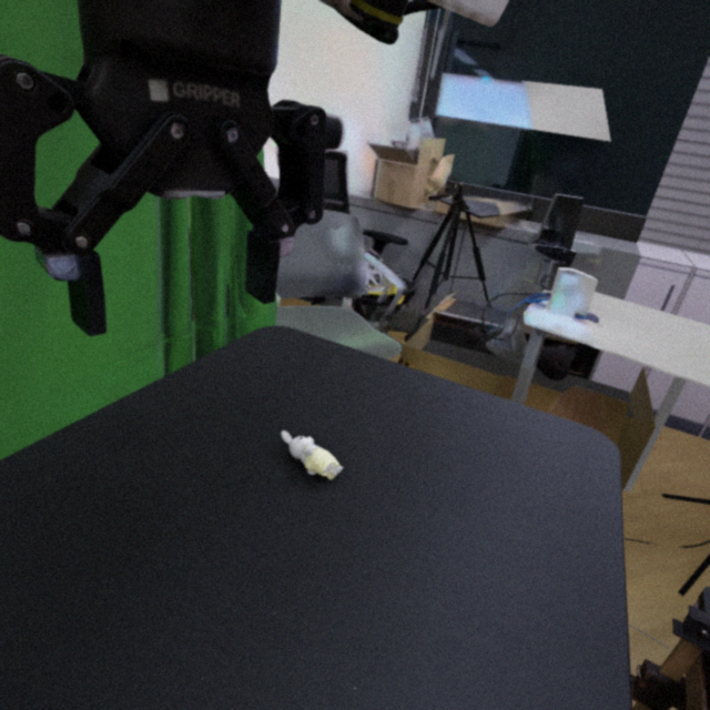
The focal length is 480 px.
<question>What distance separates the point at (221, 707) from the camera? Report lengths in cm. Digits only.</question>
<answer>36.3</answer>
<question>What distance separates the point at (192, 160) from the camera? Report lengths in cm. Digits only.</question>
<answer>20.6</answer>
<question>What distance separates the point at (159, 682) from the camera? Report lengths in cm. Digits only.</question>
<answer>37.2</answer>
